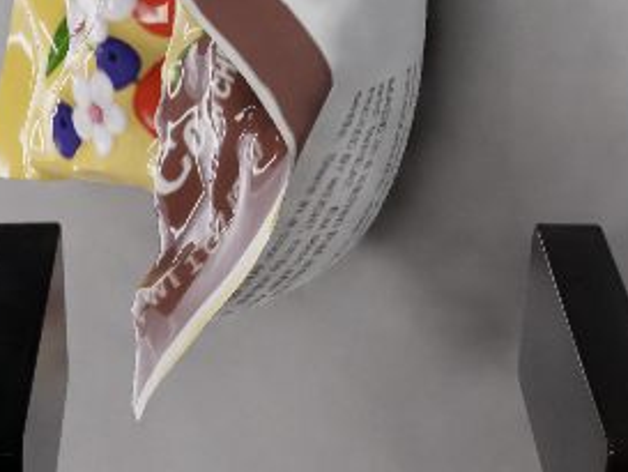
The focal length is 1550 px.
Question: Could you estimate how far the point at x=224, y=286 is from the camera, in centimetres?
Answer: Depth: 19.8 centimetres.

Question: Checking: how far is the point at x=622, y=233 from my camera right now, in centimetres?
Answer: 22.1 centimetres or so.

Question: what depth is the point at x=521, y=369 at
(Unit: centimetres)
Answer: Maybe 17.5 centimetres.

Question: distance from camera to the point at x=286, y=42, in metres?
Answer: 0.184 metres or so.

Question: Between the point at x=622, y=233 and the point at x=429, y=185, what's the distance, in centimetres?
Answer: Just about 3.5 centimetres.

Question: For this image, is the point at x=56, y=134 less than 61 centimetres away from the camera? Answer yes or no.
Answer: yes

